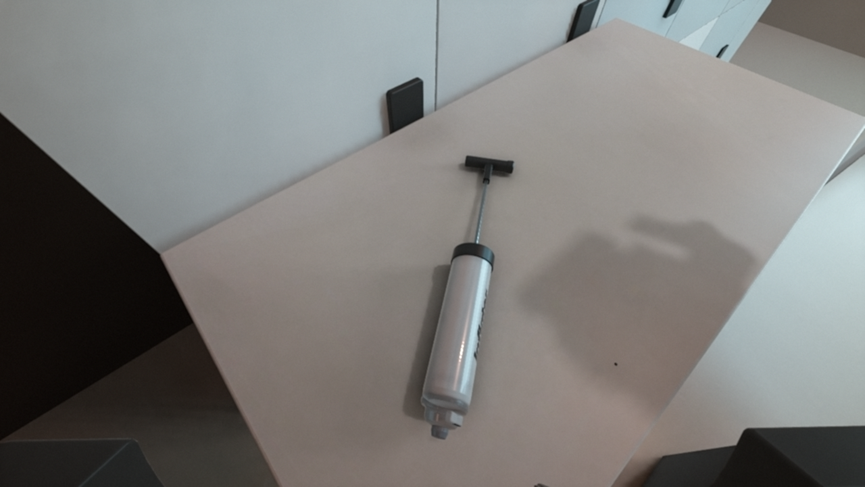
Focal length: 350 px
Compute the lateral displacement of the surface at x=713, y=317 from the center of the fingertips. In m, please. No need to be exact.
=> Right: 0.24 metres.
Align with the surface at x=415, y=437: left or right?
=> Left.
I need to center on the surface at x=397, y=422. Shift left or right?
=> Left.
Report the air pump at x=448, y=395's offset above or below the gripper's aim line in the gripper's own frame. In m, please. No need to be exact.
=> Down: 0.03 metres.
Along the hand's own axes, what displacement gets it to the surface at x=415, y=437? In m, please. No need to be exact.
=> Left: 0.01 metres, down: 0.07 metres, forward: 0.10 metres.
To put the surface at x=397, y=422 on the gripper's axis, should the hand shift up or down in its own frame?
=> Down.
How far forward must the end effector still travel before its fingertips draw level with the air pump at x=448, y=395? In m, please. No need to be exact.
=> 0.10 metres.
